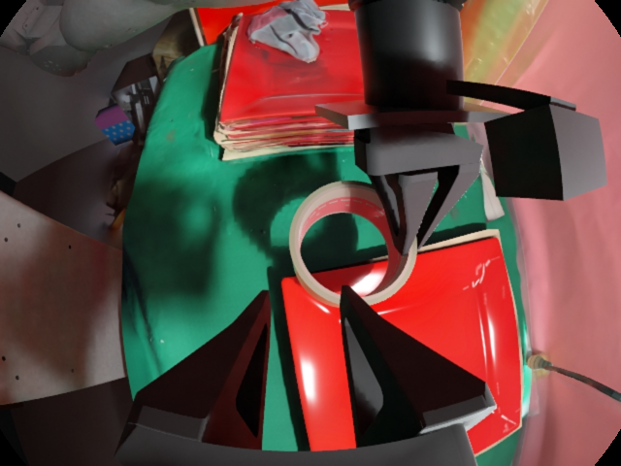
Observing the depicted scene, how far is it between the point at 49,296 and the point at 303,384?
0.875ft

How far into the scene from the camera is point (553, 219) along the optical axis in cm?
22.6

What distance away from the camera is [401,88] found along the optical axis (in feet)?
0.319

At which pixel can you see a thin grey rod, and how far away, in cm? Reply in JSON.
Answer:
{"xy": [552, 368], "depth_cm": 16.0}

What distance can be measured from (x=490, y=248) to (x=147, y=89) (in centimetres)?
149.2

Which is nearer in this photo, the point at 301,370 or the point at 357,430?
the point at 357,430

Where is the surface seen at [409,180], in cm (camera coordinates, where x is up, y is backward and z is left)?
(2.4, -10.6, -4.5)

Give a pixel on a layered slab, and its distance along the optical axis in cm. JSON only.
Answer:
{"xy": [217, 138], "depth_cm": 25.7}

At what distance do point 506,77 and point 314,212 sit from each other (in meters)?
0.396

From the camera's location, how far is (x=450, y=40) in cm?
7.9

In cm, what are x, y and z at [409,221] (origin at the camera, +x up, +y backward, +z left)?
(0.6, -13.3, -5.5)

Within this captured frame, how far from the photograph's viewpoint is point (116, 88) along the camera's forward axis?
0.904 m

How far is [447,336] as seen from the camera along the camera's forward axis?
8.86 inches

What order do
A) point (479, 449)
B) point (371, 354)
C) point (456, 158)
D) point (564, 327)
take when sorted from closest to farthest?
point (371, 354), point (456, 158), point (479, 449), point (564, 327)

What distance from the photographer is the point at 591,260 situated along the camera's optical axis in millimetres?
161

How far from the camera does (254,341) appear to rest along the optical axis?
0.077m

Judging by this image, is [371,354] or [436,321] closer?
[371,354]

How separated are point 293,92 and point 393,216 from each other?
191mm

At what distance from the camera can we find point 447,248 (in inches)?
9.70
